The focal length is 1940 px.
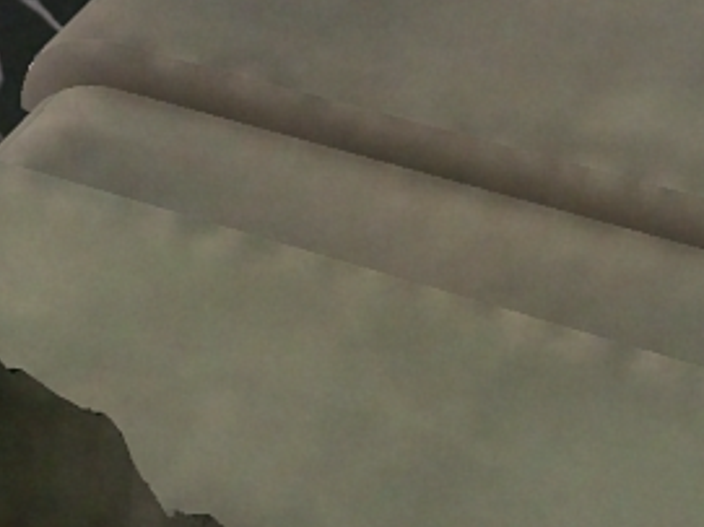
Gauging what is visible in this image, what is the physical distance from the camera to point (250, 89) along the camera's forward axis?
23.8 cm

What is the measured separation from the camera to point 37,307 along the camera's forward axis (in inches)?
5.07

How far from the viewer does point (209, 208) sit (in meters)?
0.228

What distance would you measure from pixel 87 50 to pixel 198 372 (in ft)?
0.430

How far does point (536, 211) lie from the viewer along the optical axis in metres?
0.225

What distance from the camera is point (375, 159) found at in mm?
236

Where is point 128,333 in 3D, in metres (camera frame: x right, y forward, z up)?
(-0.014, 0.126, -0.005)

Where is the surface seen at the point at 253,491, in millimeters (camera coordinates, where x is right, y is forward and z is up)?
(-6, 115, -14)

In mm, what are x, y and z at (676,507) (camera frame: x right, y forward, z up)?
(19, 113, -14)

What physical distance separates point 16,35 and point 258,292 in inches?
9.46

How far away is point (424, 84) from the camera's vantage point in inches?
9.21

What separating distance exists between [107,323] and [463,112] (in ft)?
0.356

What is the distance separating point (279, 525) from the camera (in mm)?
113

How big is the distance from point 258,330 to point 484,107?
10.9 centimetres

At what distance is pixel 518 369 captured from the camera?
0.122m

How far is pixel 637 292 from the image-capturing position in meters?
0.214
